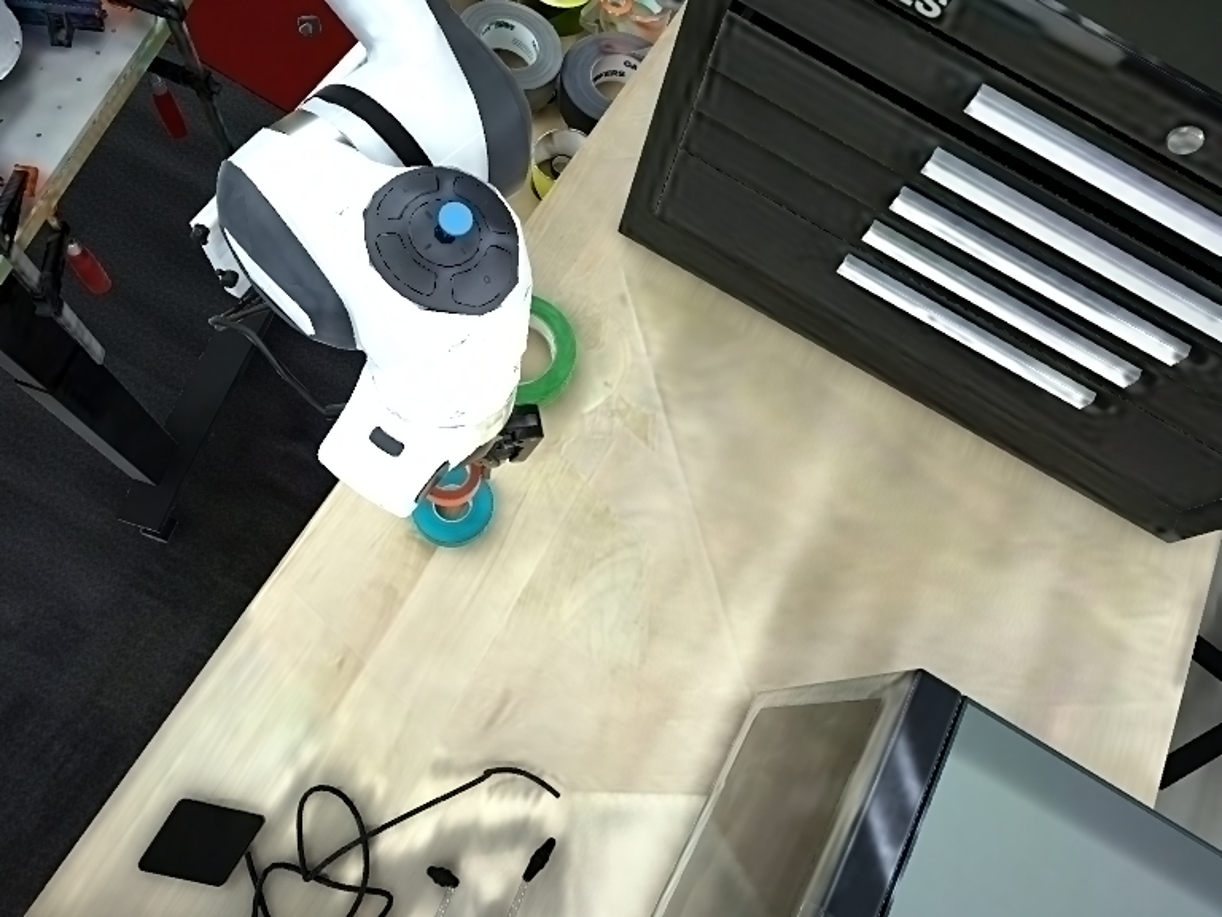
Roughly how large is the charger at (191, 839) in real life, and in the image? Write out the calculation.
Actual size ≈ 6.8 cm
Edge pixels: (157, 832), (246, 852)
Size in pixels = √((246 − 157)² + (852 − 832)²) = 91 px
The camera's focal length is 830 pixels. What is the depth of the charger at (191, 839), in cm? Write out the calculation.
Distance from the camera = focal length × actual size / size in pixels = 830 × 6.8 / 91 = 62.0 cm
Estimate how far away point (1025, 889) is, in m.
0.441
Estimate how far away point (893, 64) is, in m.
0.564
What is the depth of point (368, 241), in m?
0.359
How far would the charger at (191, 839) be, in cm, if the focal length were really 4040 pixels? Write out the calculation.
Distance from the camera = focal length × actual size / size in pixels = 4040 × 6.8 / 91 = 301.9 cm
